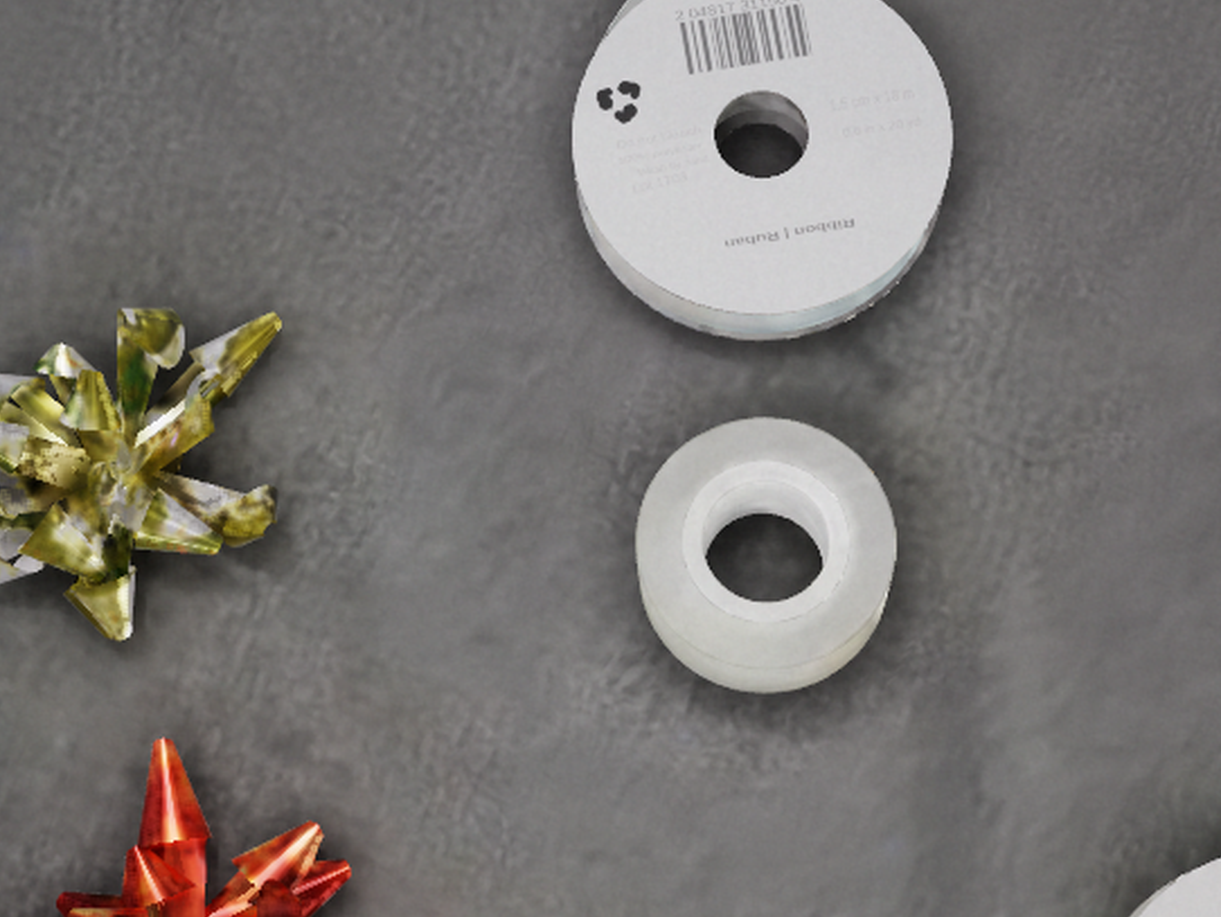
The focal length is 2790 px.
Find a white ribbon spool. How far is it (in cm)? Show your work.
Position in the image: (890, 127)
Edge pixels: (572, 127), (947, 174)
Size in the image = √((947 − 572)² + (174 − 127)²) = 378 px
Actual size ≈ 8.2 cm
Distance from the camera = focal length × actual size / size in the image = 2790 × 8.2 / 378 = 60.5 cm
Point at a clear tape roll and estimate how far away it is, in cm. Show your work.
Position in the image: (832, 512)
Edge pixels: (765, 416), (765, 693)
Size in the image = 693 − 416 = 277 px
Actual size ≈ 5.8 cm
Distance from the camera = focal length × actual size / size in the image = 2790 × 5.8 / 277 = 58.4 cm
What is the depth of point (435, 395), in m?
0.614
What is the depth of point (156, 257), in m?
0.629
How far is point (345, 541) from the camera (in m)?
0.606
